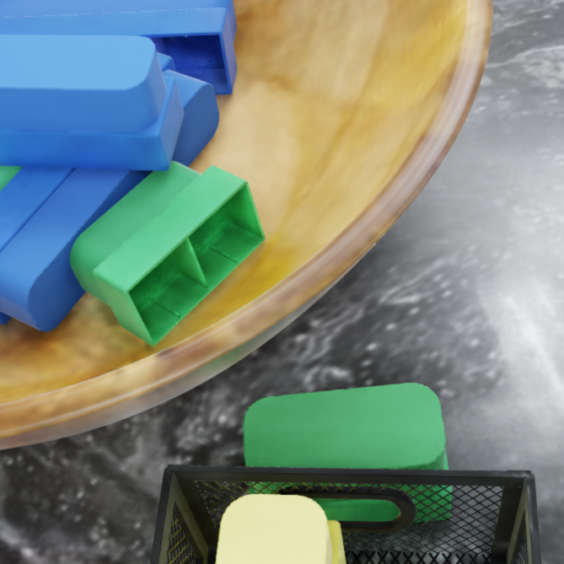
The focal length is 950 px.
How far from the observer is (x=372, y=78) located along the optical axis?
0.377m

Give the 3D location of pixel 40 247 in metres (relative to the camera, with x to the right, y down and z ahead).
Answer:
(-0.087, -0.012, 0.345)

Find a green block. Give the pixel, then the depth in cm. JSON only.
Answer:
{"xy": [180, 235], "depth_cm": 33.7}

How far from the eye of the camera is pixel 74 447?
33.4cm

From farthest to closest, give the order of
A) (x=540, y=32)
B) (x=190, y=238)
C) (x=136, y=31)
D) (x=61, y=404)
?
(x=540, y=32)
(x=136, y=31)
(x=190, y=238)
(x=61, y=404)

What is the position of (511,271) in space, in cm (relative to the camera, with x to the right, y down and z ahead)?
(8.6, -0.4, 35.9)

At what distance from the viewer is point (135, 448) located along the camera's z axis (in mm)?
331

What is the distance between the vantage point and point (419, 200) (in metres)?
0.385

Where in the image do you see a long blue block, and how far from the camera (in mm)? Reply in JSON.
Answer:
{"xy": [118, 128], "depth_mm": 347}

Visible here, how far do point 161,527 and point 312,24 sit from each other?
0.249 meters

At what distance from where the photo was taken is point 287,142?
403 mm

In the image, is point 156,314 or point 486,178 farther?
point 486,178

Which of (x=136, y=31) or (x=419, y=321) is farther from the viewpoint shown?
(x=136, y=31)

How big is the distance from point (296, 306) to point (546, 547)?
119 mm

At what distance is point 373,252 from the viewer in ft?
1.218

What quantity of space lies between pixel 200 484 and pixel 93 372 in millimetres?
59

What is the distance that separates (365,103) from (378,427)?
0.147 metres

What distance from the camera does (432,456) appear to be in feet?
0.900

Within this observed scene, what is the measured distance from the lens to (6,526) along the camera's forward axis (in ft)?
1.043
